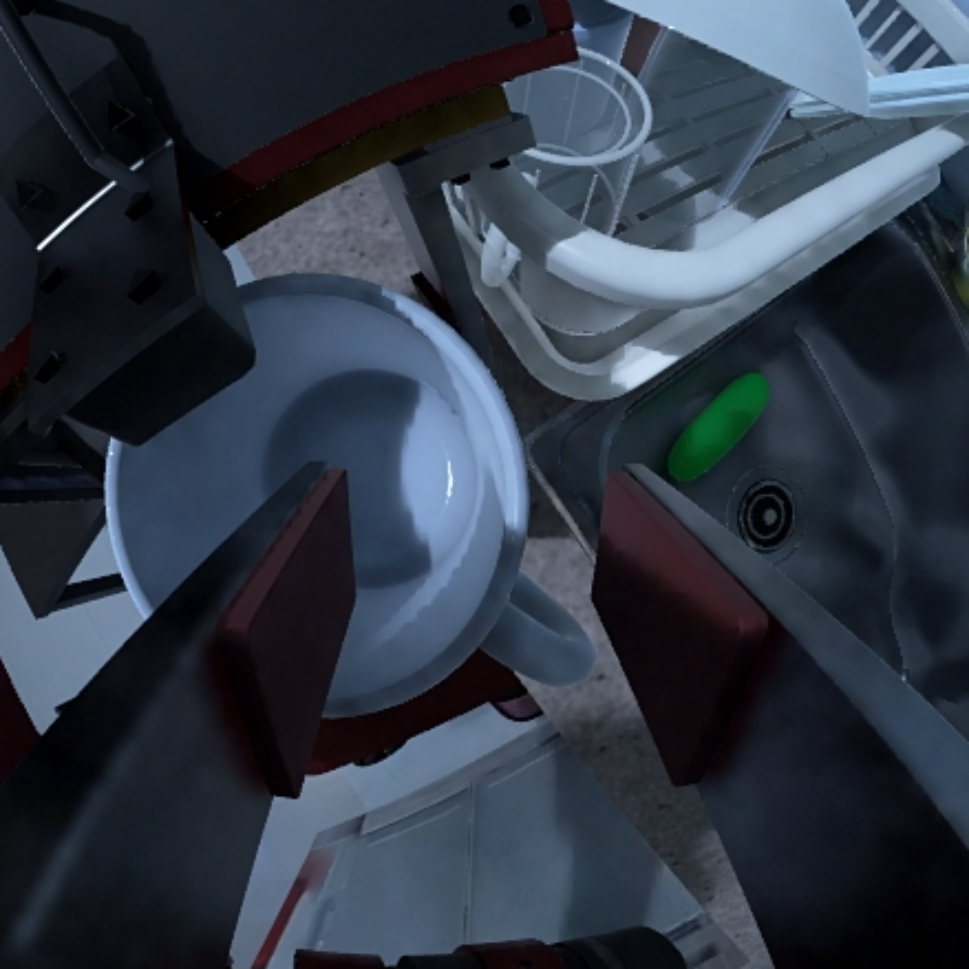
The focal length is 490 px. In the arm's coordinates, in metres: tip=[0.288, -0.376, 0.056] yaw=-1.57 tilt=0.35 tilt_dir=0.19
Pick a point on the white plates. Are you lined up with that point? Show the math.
White plates: at (886, 104)
Going straight down, the gripper lands at: (479, 516)
Gap right in the picture ~ 0.177 m
Gap up in the picture ~ 0.169 m
Picture right, in the arm's axes = (cos(yaw), sin(yaw)) = (cos(-1.57), sin(-1.57)) = (0.001, -1.000)
Picture up, in the arm's axes = (-sin(yaw), cos(yaw)) = (1.000, 0.001)
Move = gap right * picture right + gap up * picture up = 0.177 * (0.001, -1.000) + 0.169 * (1.000, 0.001) = (0.169, -0.177) m
Goal = tip + move = (0.288, -0.376) + (0.169, -0.177) = (0.457, -0.553) m
Length of the move = sqrt(0.169**2 + (-0.177)**2) = 0.245 m
Lined up (within 0.02 m)? 0.245 >= 0.02, so no
